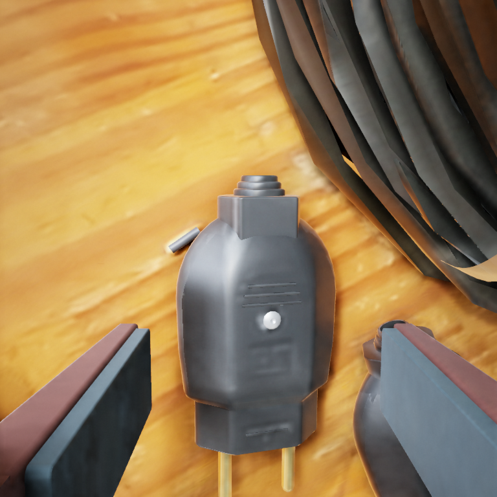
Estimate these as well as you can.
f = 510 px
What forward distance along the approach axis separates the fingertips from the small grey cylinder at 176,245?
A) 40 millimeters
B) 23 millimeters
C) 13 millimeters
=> B
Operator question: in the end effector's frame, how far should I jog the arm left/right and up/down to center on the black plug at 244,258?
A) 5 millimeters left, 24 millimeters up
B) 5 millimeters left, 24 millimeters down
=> A
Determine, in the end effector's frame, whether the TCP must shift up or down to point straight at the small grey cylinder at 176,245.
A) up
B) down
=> A
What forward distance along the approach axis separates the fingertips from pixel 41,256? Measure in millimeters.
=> 16 millimeters
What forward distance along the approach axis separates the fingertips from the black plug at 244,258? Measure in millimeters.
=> 8 millimeters
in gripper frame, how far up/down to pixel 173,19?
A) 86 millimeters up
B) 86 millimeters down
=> A
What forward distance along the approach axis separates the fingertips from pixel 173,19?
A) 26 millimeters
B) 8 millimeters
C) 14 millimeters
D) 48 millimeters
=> A
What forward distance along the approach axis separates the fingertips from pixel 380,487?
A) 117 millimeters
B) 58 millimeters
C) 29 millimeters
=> C
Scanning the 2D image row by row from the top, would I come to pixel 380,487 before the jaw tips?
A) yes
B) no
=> B
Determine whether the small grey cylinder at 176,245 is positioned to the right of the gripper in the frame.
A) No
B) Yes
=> A
